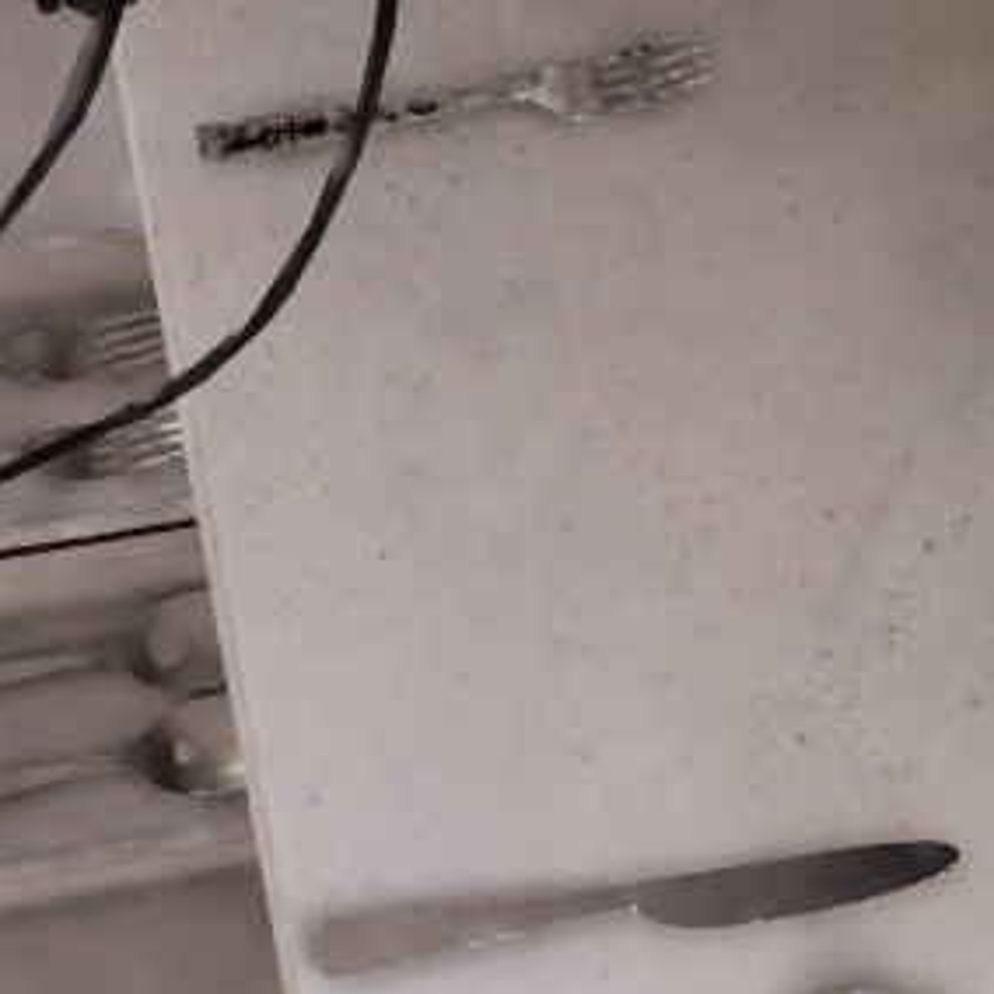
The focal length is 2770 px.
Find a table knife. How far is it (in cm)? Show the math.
Position in the image: (873, 866)
Edge pixels: (318, 952), (955, 864)
Size in pixels = sqrt((955 - 318)^2 + (952 - 864)^2) = 643 px
Actual size ≈ 22.8 cm
Depth = focal length * actual size / size in pixels = 2770 * 22.8 / 643 = 98.2 cm
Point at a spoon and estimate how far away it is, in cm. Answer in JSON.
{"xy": [166, 775], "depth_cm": 112.0}
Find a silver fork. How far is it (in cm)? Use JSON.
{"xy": [568, 78], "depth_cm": 105.1}
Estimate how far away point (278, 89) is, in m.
1.04
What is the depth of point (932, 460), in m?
1.02
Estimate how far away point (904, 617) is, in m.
1.00
